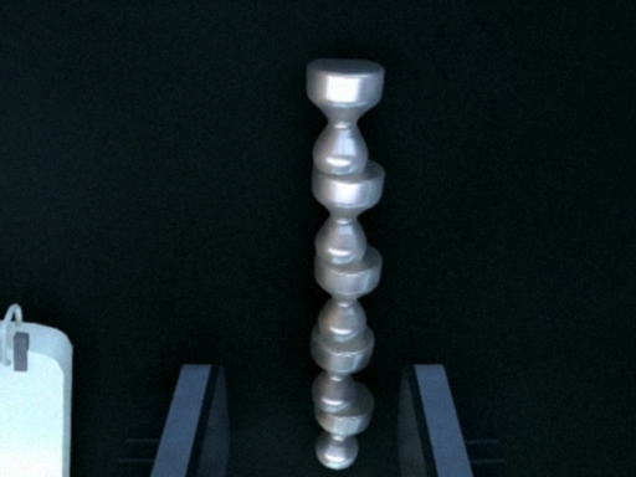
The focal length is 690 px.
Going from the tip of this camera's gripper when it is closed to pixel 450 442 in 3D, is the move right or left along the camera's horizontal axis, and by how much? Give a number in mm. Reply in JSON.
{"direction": "right", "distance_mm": 21}

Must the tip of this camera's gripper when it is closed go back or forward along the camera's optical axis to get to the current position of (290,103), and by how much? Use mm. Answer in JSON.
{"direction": "back", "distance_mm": 20}

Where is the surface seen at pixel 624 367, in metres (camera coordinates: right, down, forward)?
(0.061, 0.026, 0.137)

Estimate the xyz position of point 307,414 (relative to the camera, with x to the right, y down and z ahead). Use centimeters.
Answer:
(-0.2, 3.4, 13.5)

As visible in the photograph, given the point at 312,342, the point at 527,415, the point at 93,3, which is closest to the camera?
the point at 93,3

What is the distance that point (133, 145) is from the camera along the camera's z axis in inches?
4.10

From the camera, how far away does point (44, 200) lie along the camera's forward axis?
107 mm

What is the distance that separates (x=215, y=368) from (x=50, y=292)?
30mm

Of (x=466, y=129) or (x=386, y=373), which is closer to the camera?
(x=466, y=129)

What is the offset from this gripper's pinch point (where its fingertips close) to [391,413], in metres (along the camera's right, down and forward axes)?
(0.016, 0.001, 0.014)

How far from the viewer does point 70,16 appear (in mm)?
94

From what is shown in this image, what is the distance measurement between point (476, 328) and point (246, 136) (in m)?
0.057

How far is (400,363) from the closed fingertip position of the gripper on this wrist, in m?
0.021

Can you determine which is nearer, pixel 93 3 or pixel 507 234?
pixel 93 3

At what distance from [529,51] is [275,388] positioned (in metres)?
0.074

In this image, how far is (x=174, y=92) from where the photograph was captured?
0.101 m

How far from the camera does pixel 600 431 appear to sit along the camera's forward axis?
0.146 meters

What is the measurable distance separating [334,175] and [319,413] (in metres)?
0.048

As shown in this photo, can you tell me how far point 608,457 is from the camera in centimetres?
15.1

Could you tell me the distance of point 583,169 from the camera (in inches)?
4.48

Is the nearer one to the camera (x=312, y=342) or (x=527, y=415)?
(x=312, y=342)

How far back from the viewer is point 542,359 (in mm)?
134

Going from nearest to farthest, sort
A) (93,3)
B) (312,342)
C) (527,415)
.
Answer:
(93,3)
(312,342)
(527,415)

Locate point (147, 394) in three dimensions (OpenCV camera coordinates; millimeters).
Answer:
(-32, 29, 129)

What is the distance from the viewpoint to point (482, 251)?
120 mm

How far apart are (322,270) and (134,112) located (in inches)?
1.47

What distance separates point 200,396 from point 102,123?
0.046 m
